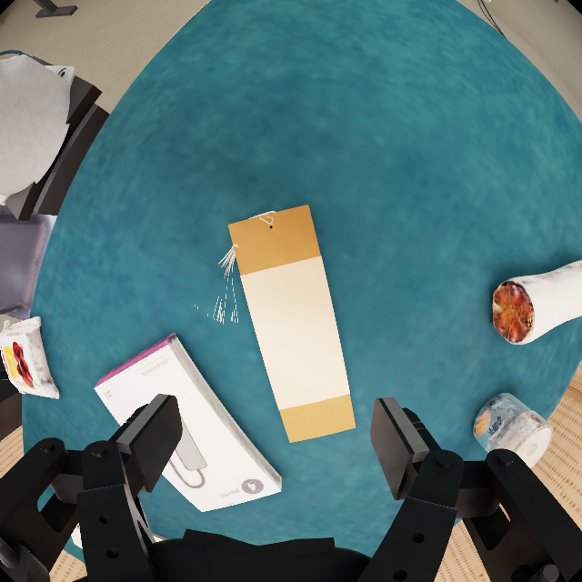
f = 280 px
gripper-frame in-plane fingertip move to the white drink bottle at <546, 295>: Right 9.3 inches, up 1.5 inches.
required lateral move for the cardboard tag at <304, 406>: Right.
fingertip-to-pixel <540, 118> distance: 17.4 inches.
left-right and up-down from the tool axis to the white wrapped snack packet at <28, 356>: Left 11.4 inches, down 1.4 inches.
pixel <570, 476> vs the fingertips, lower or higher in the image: Lower.
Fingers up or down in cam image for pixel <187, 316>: Up.
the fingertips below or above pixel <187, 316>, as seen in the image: Below.
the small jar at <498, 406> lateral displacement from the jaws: Right 9.4 inches.
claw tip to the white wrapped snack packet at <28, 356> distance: 12.1 inches.
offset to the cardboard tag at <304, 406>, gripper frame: Right 0.7 inches, down 3.0 inches, forward 5.0 inches.
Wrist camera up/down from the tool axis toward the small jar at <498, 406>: Down.
